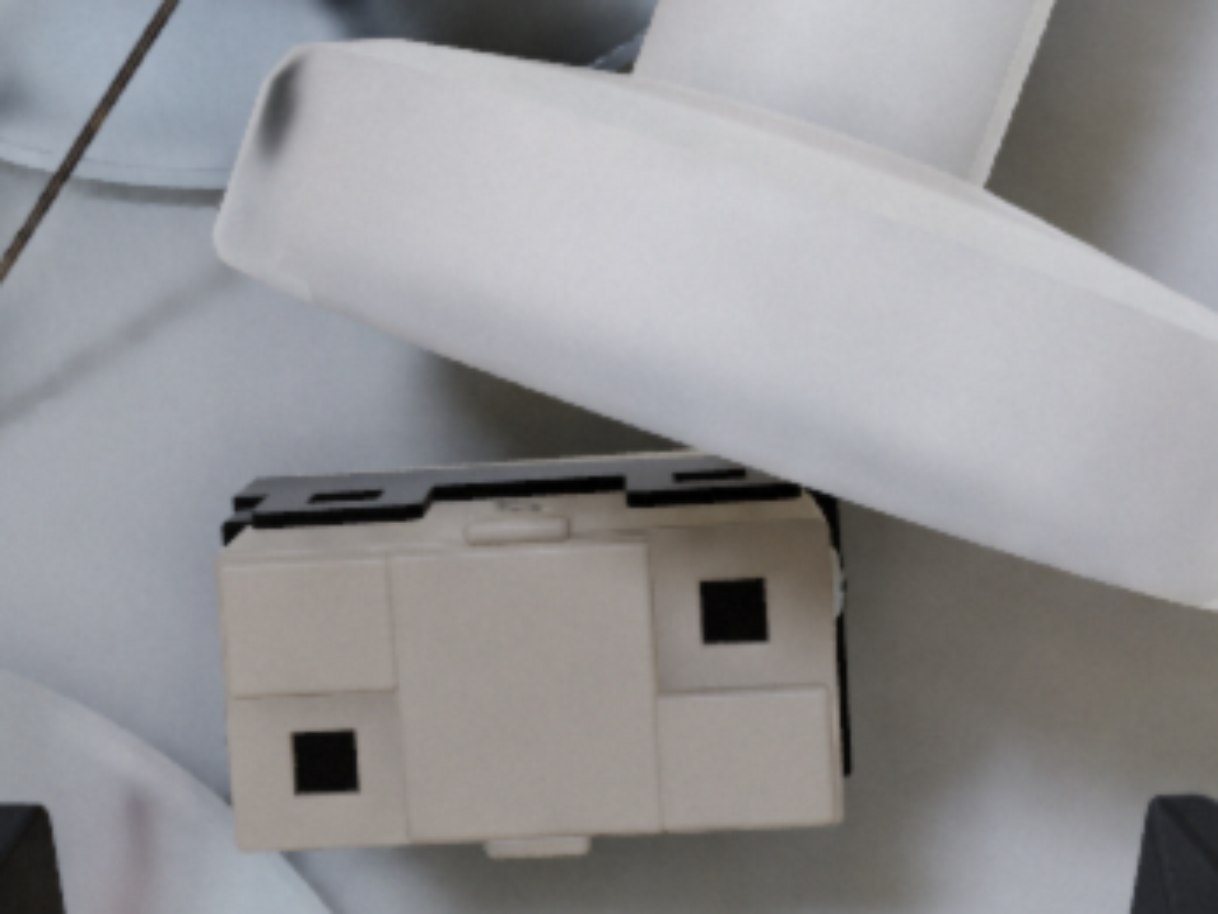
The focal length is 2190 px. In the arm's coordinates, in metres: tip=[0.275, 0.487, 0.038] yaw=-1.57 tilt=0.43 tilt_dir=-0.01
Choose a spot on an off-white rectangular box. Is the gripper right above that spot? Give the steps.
Off-white rectangular box: pixel (365, 702)
Spot straight below the gripper: (582, 764)
Gap right in the picture ≈ -0.014 m
Gap up in the picture ≈ 0.004 m
Picture right, in the arm's axes = (cos(yaw), sin(yaw)) = (cos(-1.57), sin(-1.57)) = (0.001, -1.000)
Picture up, in the arm's axes = (-sin(yaw), cos(yaw)) = (1.000, 0.001)
Move = gap right × picture right + gap up × picture up = -0.014 × (0.001, -1.000) + 0.004 × (1.000, 0.001) = (0.004, 0.014) m
Goal = tip + move = (0.275, 0.487) + (0.004, 0.014) = (0.279, 0.501) m
Distance to move = √(0.004² + 0.014²) = 0.015 m
Lined up (within 0.02 m)? 0.015 < 0.02, so yes
